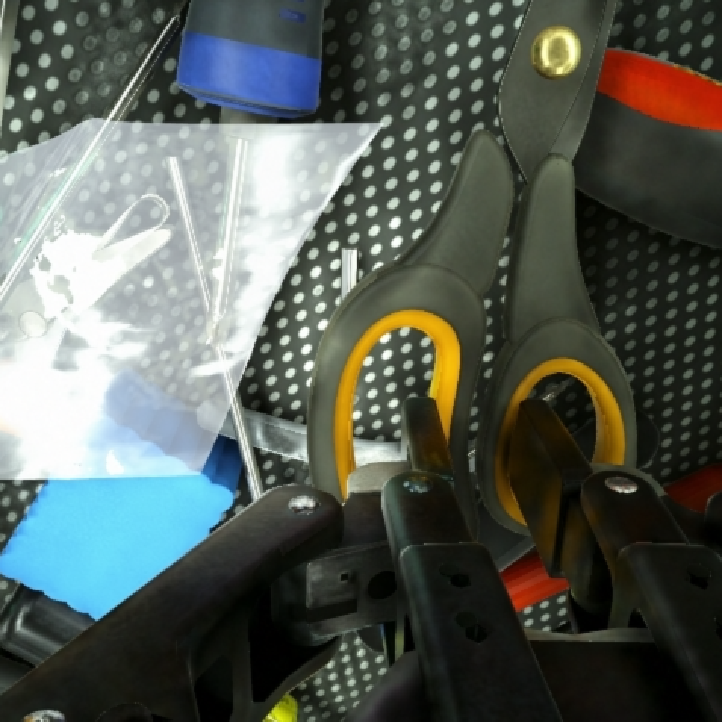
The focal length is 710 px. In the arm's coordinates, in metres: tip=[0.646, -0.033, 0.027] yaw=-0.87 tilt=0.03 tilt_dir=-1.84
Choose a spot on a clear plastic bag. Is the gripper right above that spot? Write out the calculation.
Clear plastic bag: at (79, 276)
Where the gripper would land: (437, 346)
Gap right in the picture ≈ -0.095 m
Gap up in the picture ≈ 0.029 m
Picture right, in the arm's axes = (cos(yaw), sin(yaw)) = (cos(-0.87), sin(-0.87)) = (0.645, -0.764)
Picture up, in the arm's axes = (-sin(yaw), cos(yaw)) = (0.764, 0.645)
Move = gap right × picture right + gap up × picture up = -0.095 × (0.645, -0.764) + 0.029 × (0.764, 0.645) = (-0.039, 0.091) m
Target = tip + move = (0.646, -0.033) + (-0.039, 0.091) = (0.607, 0.058) m
Distance to move = √((-0.039)² + 0.091²) = 0.099 m
Lined up (within 0.02 m)? 0.099 ≥ 0.02, so no
